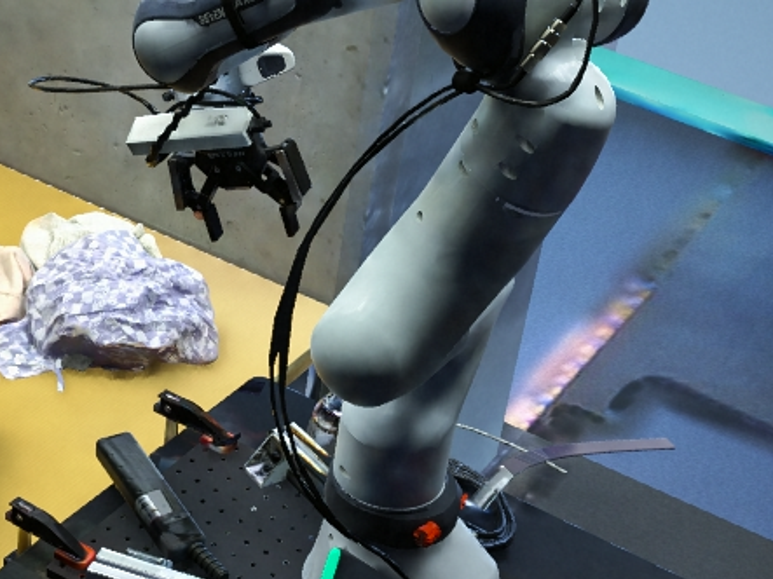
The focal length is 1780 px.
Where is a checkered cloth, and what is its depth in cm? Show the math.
Position in the image: (159, 299)
Opposite edges: (0, 327), (208, 287)
Apparent span = sqrt((208 - 0)^2 + (327 - 287)^2) = 212 px
Real span: about 27.6 cm
Depth = focal length * real span / apparent span = 1780 * 27.6 / 212 = 231.7 cm
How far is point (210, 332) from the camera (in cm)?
235.0
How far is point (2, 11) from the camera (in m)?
2.57
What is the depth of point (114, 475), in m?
1.95
